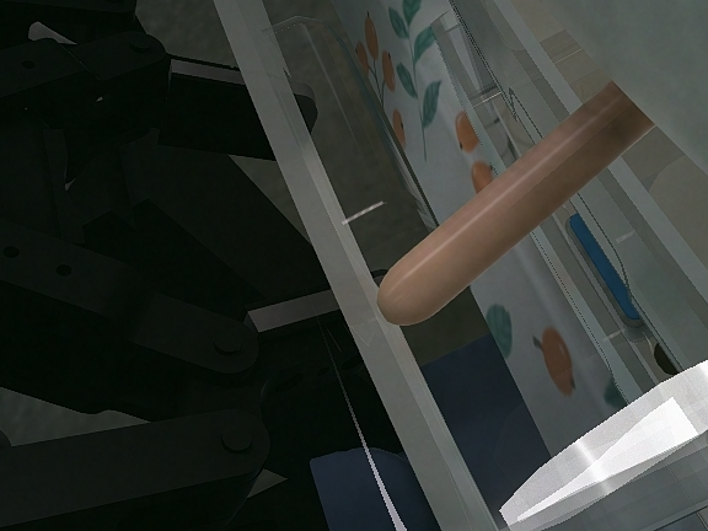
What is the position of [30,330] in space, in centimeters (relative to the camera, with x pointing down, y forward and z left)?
(1.2, 14.5, 5.9)

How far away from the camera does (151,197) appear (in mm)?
405

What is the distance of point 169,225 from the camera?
42.1 centimetres

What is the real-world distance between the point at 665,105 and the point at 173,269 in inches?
15.30

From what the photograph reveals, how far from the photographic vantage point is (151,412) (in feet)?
0.499

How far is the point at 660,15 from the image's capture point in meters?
0.080

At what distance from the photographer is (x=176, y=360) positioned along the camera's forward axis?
0.138 meters

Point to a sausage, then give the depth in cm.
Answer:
(456, 250), 14.0 cm

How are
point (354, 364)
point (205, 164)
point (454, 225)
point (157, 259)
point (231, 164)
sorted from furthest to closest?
1. point (231, 164)
2. point (205, 164)
3. point (157, 259)
4. point (354, 364)
5. point (454, 225)

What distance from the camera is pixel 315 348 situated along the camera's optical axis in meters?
0.155

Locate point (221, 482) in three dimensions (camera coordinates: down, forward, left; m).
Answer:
(0.035, 0.128, 0.021)

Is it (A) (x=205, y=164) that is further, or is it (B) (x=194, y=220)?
(A) (x=205, y=164)

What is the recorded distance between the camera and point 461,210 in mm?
143

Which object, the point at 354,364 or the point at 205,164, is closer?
the point at 354,364

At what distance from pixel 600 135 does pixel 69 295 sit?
97 millimetres

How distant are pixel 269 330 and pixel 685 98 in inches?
3.47

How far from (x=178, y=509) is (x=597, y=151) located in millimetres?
99

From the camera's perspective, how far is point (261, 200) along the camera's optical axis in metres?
0.624
